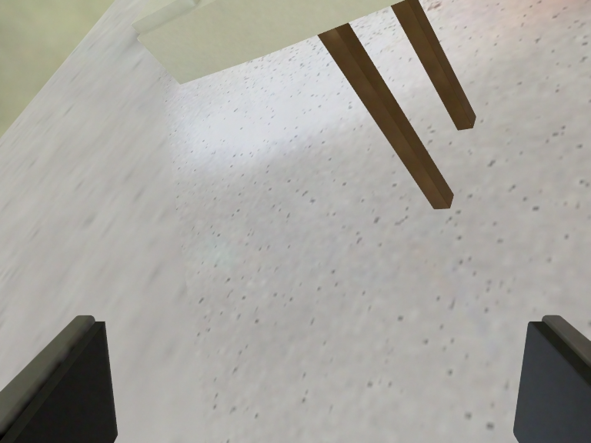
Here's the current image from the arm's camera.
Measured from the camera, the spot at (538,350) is 10.4 centimetres away.
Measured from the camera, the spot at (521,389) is 11.2 centimetres away.
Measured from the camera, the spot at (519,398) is 11.3 centimetres away.
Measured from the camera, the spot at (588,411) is 8.6 centimetres away.
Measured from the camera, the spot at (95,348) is 10.3 centimetres away.
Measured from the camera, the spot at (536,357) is 10.5 centimetres away.
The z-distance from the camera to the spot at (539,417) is 10.4 centimetres.
